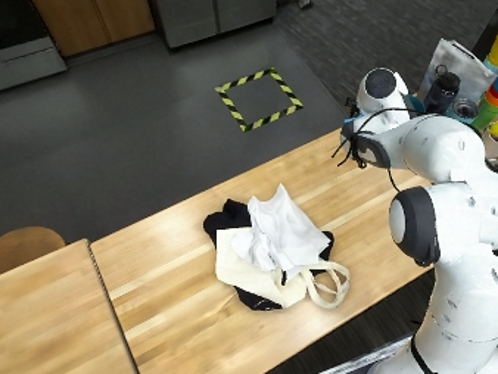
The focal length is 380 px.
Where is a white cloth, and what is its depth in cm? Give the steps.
Pixel: (277, 221)
Opposite edges: (247, 205), (303, 269)
Span in pixels = sqrt((303 - 247)^2 + (269 - 205)^2) = 85 px
True span ≈ 25.7 cm
Depth = focal length * true span / span in pixels = 380 * 25.7 / 85 = 114.9 cm
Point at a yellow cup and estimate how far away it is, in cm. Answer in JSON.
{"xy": [497, 58], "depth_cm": 124.7}
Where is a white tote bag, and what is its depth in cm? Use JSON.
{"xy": [229, 273], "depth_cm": 111.3}
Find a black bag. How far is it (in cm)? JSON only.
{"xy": [226, 220], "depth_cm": 118.1}
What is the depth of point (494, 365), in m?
0.662
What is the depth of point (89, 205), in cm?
233.0
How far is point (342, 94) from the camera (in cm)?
286.6
